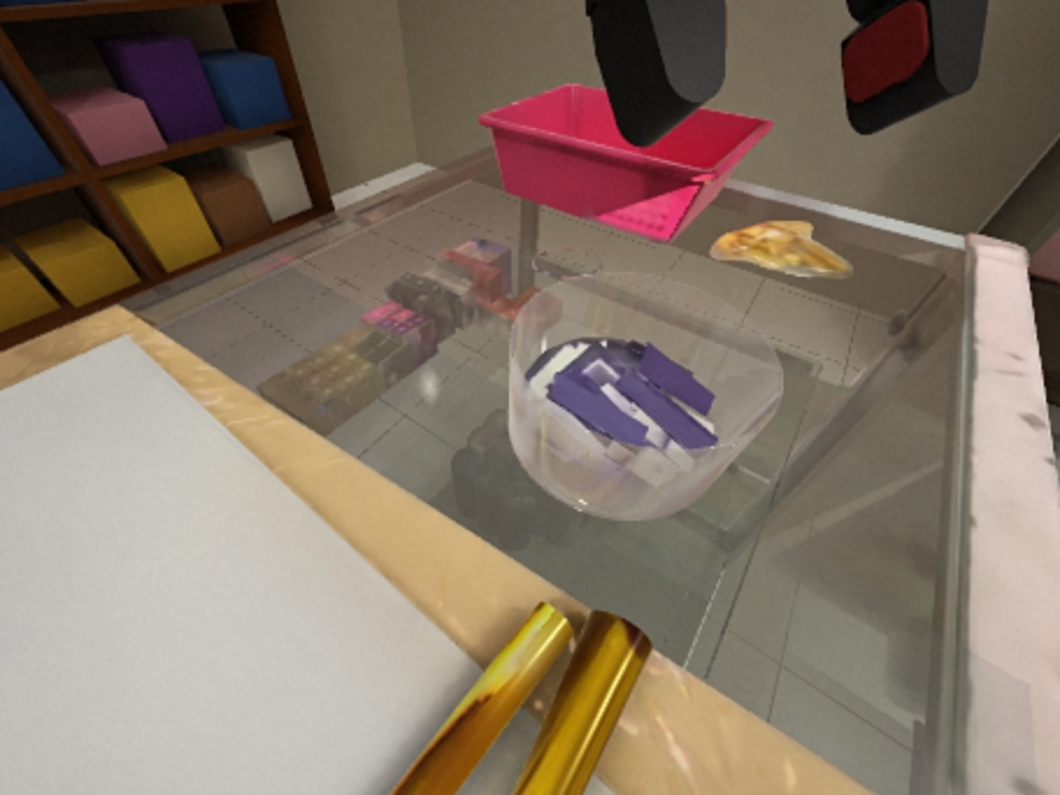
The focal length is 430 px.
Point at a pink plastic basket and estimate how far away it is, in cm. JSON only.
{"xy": [582, 135], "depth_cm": 57.2}
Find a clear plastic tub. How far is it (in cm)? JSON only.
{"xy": [719, 335], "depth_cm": 24.4}
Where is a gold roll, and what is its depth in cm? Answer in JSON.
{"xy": [617, 661], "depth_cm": 15.8}
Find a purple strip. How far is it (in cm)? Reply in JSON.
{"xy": [668, 414], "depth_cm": 23.5}
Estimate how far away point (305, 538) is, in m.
0.21
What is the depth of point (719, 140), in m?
0.48
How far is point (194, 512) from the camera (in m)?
0.22
